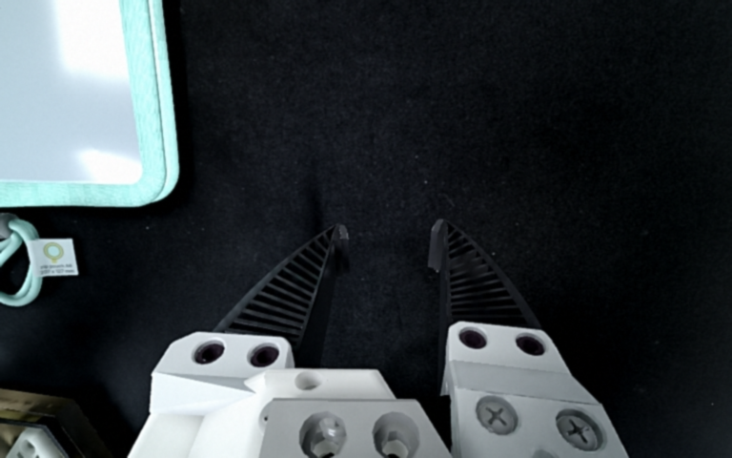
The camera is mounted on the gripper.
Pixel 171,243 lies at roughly 8 inches from the camera.
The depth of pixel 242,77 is 8 inches.
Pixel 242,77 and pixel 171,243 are 4 inches apart.
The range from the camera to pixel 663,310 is 9 inches.
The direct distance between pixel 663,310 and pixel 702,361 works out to 2 inches.
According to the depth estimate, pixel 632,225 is 8 inches from the camera.
